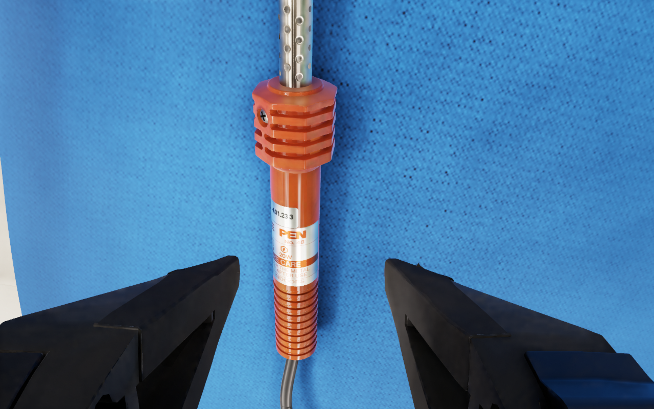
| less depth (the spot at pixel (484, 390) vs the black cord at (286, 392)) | the spot at pixel (484, 390) |
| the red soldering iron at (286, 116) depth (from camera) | 15.8 centimetres |
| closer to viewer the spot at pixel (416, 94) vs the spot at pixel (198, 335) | the spot at pixel (198, 335) |
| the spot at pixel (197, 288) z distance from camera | 12.9 centimetres |
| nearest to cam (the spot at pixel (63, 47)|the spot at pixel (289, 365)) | the spot at pixel (63, 47) |
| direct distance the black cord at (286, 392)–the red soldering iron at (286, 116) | 12.9 centimetres |
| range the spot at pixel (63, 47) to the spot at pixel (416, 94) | 11.6 centimetres |
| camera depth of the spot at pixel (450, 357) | 10.6 centimetres |
